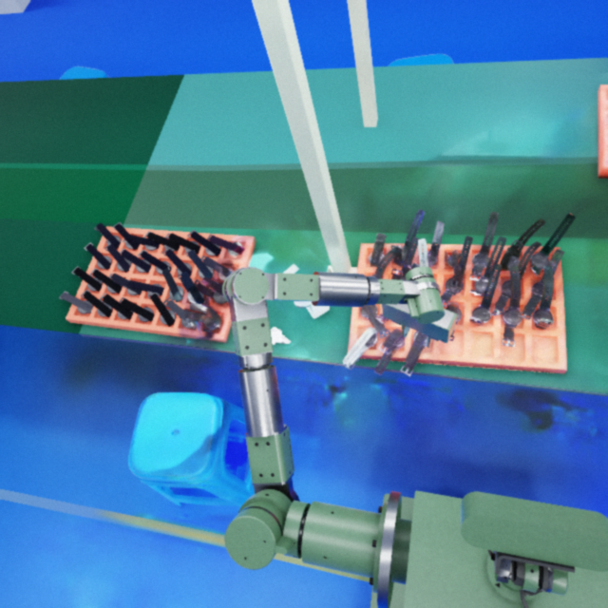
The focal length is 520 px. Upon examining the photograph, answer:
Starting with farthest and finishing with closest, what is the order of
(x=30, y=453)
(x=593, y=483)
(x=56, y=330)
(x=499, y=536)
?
(x=30, y=453) → (x=593, y=483) → (x=56, y=330) → (x=499, y=536)

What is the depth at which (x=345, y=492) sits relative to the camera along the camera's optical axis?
190.1cm

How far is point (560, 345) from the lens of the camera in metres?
1.20

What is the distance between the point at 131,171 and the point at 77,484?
1289mm

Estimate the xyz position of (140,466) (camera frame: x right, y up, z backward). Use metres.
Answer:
(-0.511, -0.508, -1.616)

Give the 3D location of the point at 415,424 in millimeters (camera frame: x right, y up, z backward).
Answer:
(422, -455, -1962)

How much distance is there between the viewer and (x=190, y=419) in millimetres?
1656

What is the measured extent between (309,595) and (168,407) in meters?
0.81

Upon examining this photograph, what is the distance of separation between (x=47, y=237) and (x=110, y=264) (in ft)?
1.04

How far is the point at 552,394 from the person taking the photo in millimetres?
1911

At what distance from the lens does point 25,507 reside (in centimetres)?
212.5

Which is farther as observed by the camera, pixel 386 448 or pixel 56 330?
pixel 386 448

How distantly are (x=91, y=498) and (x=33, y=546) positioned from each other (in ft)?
0.91

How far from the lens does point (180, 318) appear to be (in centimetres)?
144.5

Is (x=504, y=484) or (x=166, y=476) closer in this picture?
(x=166, y=476)

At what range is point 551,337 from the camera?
1223mm

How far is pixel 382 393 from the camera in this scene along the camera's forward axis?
6.696ft
